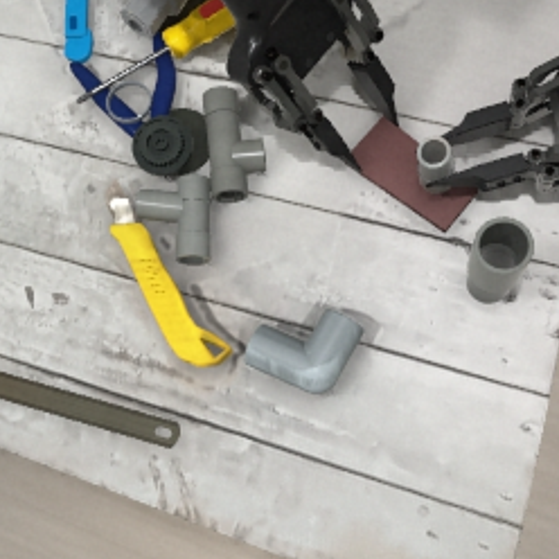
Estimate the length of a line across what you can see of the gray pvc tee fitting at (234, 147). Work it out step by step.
True size ≈ 7.5 cm
Edges: (229, 88), (240, 200)
Apparent size = √((240 − 229)² + (200 − 88)²) = 113 px
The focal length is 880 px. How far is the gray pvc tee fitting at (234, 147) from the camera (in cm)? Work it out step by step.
Distance from the camera = focal length × true size / apparent size = 880 × 7.5 / 113 = 58.4 cm
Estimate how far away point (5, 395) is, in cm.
59.3
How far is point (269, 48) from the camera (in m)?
0.504
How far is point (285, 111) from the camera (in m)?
0.524
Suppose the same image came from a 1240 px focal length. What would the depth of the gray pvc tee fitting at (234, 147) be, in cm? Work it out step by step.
Distance from the camera = focal length × true size / apparent size = 1240 × 7.5 / 113 = 82.3 cm
